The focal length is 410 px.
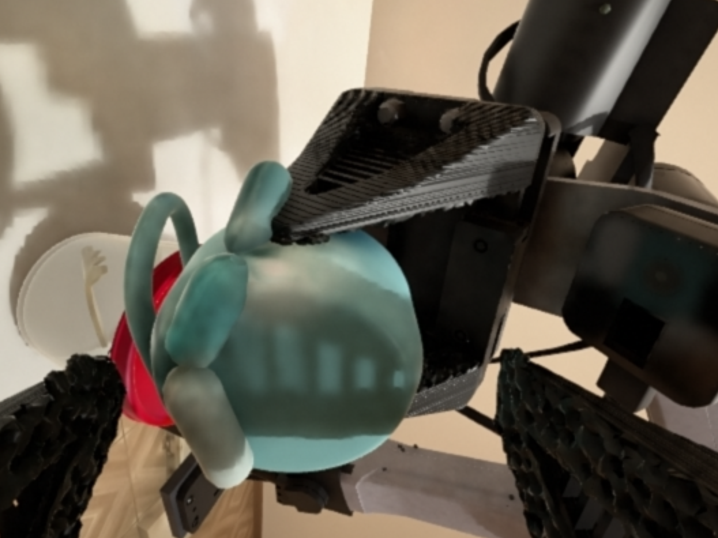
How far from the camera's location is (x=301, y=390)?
0.286 feet

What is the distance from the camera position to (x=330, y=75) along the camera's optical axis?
495 millimetres

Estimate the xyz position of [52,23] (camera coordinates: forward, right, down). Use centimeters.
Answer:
(18.5, -15.1, -12.1)

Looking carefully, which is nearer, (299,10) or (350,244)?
(350,244)

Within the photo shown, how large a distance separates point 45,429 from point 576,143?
0.827 ft

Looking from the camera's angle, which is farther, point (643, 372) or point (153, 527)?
point (153, 527)

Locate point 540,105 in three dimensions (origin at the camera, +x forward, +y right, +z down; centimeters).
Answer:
(18.4, 8.0, -7.3)

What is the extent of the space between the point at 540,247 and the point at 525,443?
0.089 meters

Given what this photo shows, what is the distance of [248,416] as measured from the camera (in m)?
0.090

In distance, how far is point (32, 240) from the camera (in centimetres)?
20.2

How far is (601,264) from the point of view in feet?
0.392

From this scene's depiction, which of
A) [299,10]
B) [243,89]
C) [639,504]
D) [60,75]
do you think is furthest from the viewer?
[299,10]

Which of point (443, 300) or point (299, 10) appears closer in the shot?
point (443, 300)

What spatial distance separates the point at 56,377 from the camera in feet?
0.231

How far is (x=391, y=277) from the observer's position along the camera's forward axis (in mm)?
94

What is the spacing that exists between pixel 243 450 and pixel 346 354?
0.034m

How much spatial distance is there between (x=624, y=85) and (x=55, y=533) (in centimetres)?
23.6

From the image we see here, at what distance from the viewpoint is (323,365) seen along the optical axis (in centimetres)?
8.4

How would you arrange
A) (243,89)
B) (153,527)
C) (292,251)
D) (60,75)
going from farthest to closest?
(153,527), (243,89), (60,75), (292,251)

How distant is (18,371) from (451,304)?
0.233 meters

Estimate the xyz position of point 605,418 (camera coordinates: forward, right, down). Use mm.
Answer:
(67, 38, 23)

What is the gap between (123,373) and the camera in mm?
173

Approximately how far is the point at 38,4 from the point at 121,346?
166mm
